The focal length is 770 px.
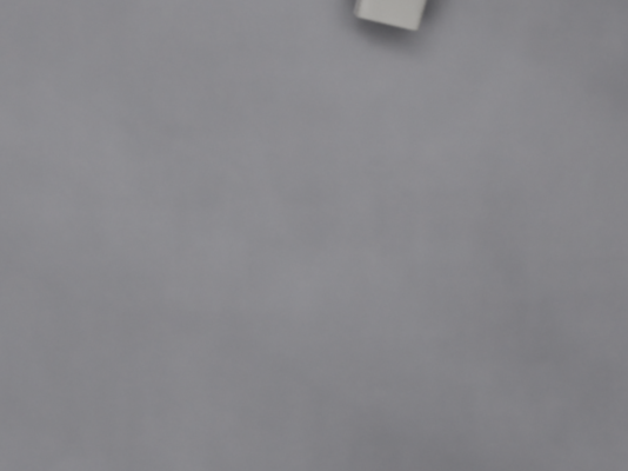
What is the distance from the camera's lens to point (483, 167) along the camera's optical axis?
0.26 m

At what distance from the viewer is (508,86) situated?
0.25 m

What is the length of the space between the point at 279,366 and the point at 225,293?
0.03m

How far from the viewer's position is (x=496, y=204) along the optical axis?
0.27 m

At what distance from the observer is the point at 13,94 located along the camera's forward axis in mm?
253

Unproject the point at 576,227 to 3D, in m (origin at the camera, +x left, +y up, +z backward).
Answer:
(-0.090, 0.003, -0.268)

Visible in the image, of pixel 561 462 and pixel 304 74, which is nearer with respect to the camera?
pixel 304 74

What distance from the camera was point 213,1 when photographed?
245mm

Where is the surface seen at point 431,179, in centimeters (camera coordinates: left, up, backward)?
(-4.0, 1.9, -26.3)

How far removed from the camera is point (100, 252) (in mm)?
269

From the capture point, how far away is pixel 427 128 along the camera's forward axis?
0.26m

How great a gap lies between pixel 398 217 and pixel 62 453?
0.513 feet

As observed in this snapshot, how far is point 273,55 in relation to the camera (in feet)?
0.82

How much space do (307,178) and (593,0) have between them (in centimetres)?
10.7

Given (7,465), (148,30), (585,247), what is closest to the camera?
(148,30)

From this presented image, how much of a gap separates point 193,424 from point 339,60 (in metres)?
0.14

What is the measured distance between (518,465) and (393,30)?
0.17 m

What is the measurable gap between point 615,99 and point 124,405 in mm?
204

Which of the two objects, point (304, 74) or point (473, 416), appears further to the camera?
point (473, 416)

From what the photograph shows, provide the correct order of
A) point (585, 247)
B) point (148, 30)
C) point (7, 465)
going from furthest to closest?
point (7, 465)
point (585, 247)
point (148, 30)

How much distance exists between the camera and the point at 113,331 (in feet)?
0.91

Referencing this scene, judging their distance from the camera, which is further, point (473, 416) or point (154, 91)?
point (473, 416)

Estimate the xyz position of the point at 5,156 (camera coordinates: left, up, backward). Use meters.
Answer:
(0.104, 0.027, -0.259)
